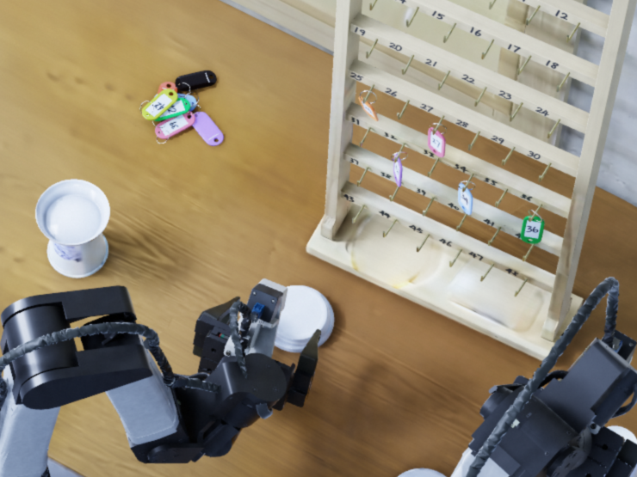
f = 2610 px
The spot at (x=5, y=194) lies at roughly 2.98 metres from the camera.
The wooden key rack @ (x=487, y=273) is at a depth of 2.83 metres.
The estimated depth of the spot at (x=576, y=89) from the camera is 2.87 metres.
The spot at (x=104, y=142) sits 3.02 metres from the camera.
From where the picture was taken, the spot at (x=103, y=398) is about 2.87 metres away.
